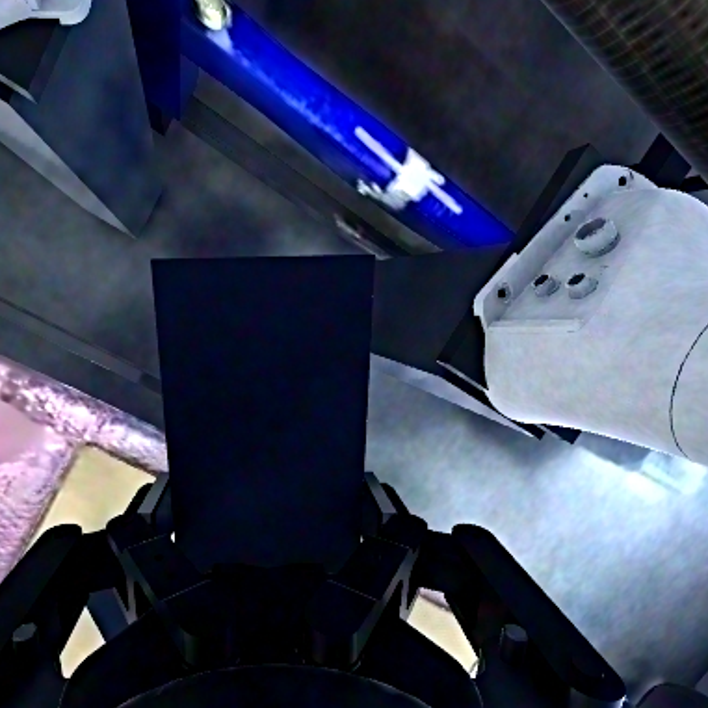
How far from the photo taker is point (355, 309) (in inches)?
5.85

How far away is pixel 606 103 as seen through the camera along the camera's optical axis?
1.488m

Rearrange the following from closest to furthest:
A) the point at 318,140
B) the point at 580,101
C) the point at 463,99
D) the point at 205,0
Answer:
the point at 205,0 → the point at 318,140 → the point at 463,99 → the point at 580,101

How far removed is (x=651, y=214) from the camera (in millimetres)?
362

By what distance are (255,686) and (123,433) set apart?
1.473 feet

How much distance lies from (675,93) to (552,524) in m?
1.578

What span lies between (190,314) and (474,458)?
1505mm

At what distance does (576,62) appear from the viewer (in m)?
1.424

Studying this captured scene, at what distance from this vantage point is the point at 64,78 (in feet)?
0.976

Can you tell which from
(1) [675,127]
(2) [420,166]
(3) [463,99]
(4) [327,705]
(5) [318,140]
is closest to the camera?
(4) [327,705]

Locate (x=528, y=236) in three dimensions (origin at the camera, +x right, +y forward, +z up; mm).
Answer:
(126, 398, 88)

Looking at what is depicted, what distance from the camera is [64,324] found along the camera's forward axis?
3.015ft

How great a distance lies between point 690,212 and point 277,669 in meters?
0.407

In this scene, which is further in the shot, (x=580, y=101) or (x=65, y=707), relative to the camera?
(x=580, y=101)

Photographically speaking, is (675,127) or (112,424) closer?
(112,424)

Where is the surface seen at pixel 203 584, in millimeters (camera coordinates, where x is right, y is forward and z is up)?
(-36, 83, -54)

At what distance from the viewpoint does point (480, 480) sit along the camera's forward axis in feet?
5.088

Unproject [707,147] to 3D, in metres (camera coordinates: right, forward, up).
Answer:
(0.337, 0.558, 0.200)

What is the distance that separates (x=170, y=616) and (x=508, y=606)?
79 millimetres

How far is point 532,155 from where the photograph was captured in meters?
1.415

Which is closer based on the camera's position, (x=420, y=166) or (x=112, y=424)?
(x=112, y=424)

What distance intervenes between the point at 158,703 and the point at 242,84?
2.306 ft

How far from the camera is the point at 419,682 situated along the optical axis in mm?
78
